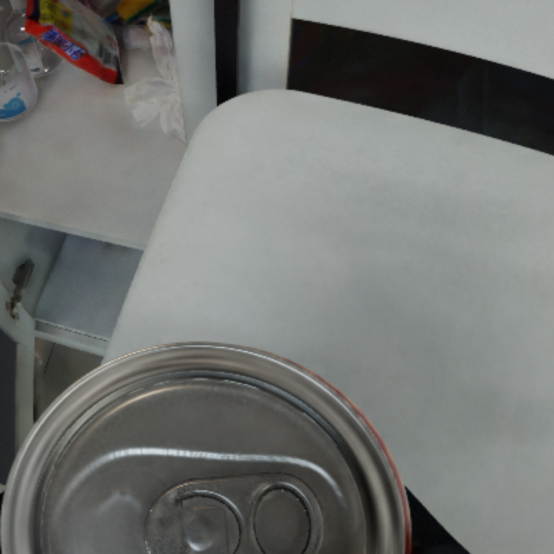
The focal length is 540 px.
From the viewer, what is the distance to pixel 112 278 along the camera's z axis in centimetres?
101.5

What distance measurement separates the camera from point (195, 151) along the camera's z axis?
0.27m

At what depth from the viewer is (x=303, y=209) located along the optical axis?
0.850ft

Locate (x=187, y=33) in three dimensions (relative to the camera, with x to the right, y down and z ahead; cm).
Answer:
(-5.2, -13.9, 28.4)

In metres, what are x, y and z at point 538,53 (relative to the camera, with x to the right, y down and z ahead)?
(0.139, -0.116, 0.244)

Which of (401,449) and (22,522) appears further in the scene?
(401,449)

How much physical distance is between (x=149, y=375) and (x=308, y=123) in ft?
0.76

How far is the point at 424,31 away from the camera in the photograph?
0.824 ft

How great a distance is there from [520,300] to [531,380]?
40 mm

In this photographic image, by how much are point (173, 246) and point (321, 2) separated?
0.474 feet

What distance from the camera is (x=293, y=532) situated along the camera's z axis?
68 millimetres

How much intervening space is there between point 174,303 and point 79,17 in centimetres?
56.4

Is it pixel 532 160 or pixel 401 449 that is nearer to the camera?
pixel 401 449

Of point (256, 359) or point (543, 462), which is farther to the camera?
point (543, 462)

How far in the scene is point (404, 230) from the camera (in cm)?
25.7

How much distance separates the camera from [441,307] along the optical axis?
0.786 ft

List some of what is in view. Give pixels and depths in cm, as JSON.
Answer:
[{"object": "snack bag", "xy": [84, 32], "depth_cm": 61.7}]

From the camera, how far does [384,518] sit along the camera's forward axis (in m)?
0.07
